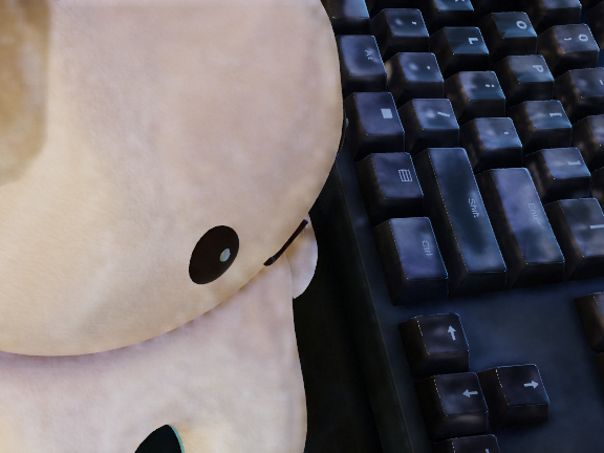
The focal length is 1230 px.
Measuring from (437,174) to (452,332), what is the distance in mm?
55

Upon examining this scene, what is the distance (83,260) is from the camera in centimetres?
21.5

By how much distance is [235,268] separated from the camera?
0.238m

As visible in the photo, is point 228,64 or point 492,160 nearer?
point 228,64

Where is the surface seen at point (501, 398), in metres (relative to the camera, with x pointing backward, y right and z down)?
(-0.353, 0.057, 0.050)

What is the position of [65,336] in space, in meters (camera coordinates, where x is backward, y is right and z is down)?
(-0.231, -0.045, 0.021)

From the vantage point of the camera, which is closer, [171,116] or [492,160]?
[171,116]

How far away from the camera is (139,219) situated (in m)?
0.212

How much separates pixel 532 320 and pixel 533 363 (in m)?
0.014

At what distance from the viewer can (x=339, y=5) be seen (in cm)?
41.8

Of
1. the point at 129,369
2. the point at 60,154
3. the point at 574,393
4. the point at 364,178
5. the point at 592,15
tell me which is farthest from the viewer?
the point at 592,15

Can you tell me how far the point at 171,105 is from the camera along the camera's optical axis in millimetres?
212

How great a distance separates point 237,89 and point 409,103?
187mm

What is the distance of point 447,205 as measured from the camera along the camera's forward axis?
38.4cm

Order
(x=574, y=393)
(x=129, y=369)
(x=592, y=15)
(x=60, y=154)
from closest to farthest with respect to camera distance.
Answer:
1. (x=60, y=154)
2. (x=129, y=369)
3. (x=574, y=393)
4. (x=592, y=15)

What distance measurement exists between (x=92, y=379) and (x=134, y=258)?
45 mm

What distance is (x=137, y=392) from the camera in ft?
0.839

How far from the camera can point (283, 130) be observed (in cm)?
23.3

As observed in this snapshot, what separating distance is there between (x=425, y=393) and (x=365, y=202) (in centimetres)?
6.8

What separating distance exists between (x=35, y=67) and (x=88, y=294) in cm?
4.3

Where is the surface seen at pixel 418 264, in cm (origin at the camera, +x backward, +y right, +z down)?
(-37.1, 3.5, 1.2)

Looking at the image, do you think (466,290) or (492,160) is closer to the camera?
(466,290)

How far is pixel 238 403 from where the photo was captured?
271mm
